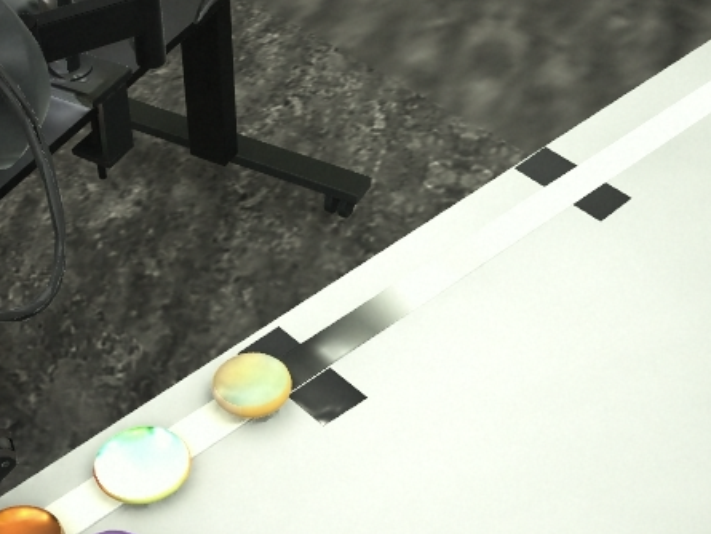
the point at 162,115 camera depth: 244 cm
the point at 663,418 depth: 98 cm
deeper object, the point at 155,184 vs the iridescent white disc at 158,464: the point at 155,184
estimated 3D distance, the iridescent white disc at 158,464 to the point at 162,115: 160 cm
Euclidean the point at 275,218–the point at 192,255: 18 cm
nearer the camera, the point at 590,266 or the point at 275,218: the point at 590,266
distance camera to the point at 192,255: 228 cm
